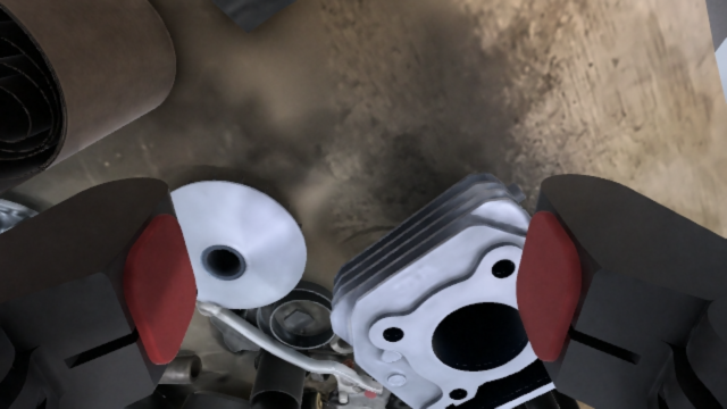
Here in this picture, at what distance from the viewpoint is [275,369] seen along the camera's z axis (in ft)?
1.03

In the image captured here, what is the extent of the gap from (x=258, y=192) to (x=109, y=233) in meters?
0.16

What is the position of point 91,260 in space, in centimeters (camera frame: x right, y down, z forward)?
(-5.6, 1.2, 7.9)

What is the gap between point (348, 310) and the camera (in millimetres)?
205

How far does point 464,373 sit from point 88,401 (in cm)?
17.8

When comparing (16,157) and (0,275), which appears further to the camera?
(16,157)

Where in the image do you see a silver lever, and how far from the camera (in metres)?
[350, 383], 0.337 metres

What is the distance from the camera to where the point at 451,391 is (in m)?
0.23

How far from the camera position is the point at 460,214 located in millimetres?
187

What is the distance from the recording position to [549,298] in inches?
3.63

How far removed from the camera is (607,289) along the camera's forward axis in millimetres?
77

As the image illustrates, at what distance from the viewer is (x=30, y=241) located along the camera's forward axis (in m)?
0.09

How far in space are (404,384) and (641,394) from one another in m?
0.16

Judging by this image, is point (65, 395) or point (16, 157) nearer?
point (65, 395)

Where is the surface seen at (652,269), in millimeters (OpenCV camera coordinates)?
(57, 13, 75)

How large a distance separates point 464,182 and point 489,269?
4.8 centimetres

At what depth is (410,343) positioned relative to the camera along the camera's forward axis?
0.20 meters

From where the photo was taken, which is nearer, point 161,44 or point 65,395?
point 65,395
